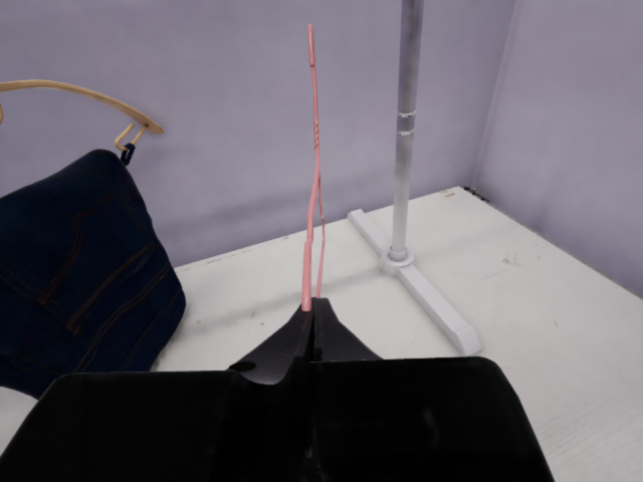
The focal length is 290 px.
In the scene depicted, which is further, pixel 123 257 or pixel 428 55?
pixel 428 55

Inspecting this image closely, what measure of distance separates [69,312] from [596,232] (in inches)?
30.42

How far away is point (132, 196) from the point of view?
15.39 inches

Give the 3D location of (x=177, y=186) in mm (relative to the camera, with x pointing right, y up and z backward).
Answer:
(-268, 102, -543)

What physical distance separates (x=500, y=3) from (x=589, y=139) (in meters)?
0.286

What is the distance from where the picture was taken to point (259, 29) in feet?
1.488

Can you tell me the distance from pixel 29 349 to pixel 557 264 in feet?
2.360

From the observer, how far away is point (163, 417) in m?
0.030

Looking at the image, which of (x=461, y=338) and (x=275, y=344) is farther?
(x=461, y=338)

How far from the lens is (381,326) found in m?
0.440

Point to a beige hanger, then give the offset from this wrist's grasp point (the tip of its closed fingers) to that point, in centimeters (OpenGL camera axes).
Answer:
(95, 95), offset (-27.0, 20.4, -21.4)

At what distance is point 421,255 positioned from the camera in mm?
550

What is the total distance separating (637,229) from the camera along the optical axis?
1.478 feet

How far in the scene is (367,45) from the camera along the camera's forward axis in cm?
51.2

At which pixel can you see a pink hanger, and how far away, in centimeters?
(309,236), 18.1 centimeters

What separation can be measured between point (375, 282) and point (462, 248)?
0.620 ft

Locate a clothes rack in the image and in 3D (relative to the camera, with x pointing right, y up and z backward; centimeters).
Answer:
(431, 304), at (16.3, -9.5, -43.3)

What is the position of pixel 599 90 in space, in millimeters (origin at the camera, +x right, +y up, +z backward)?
(426, 230, -447)

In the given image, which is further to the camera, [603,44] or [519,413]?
[603,44]

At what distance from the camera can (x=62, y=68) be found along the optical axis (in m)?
0.406
